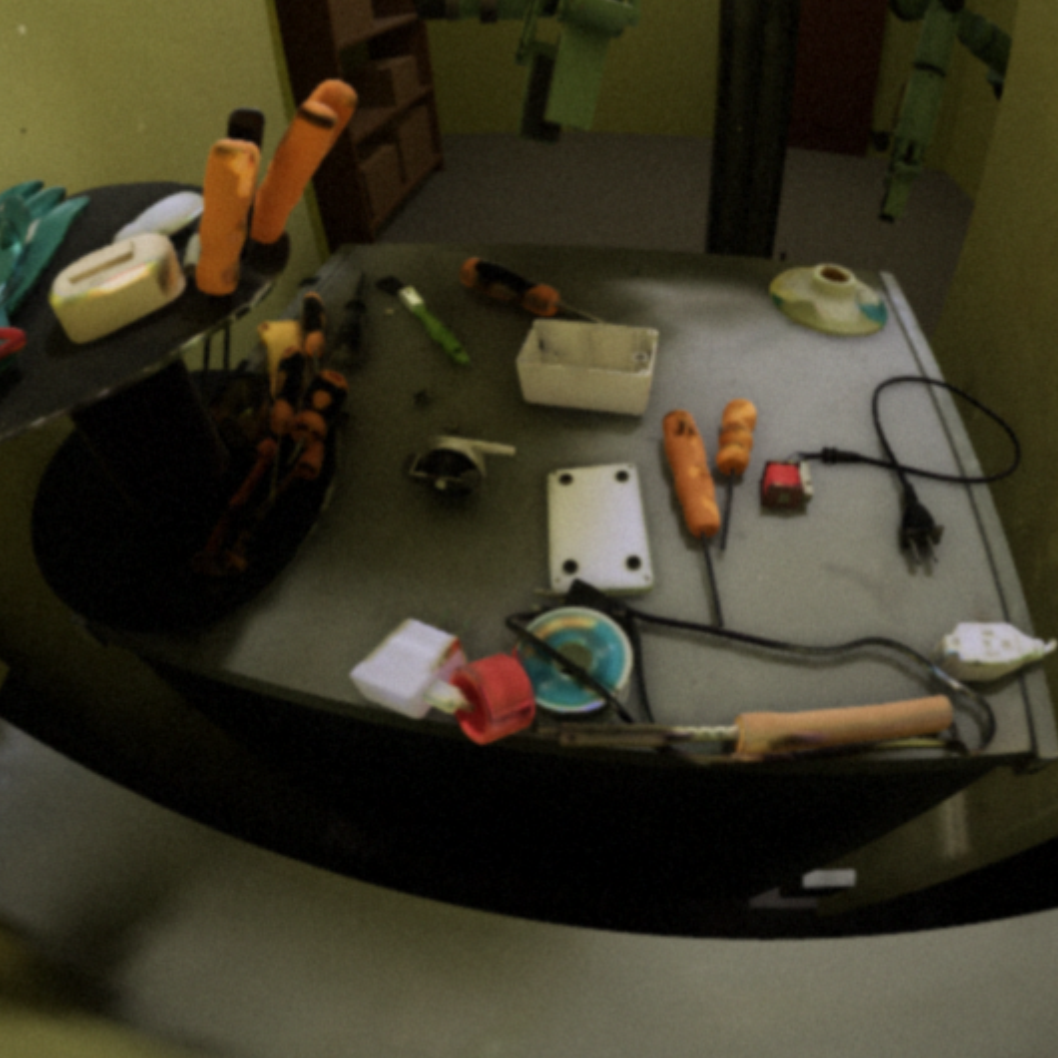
Q1. I'm curious how wide the white open box is. (Unit: cm)
A1. about 9.3 centimeters

Q2. Say which is nearer to the lens: the white lid or the white rounded block at (170, 220).
A2. the white rounded block

Q3. Which object lies further away from the lens, the white open box or the white charger?
A3. the white open box

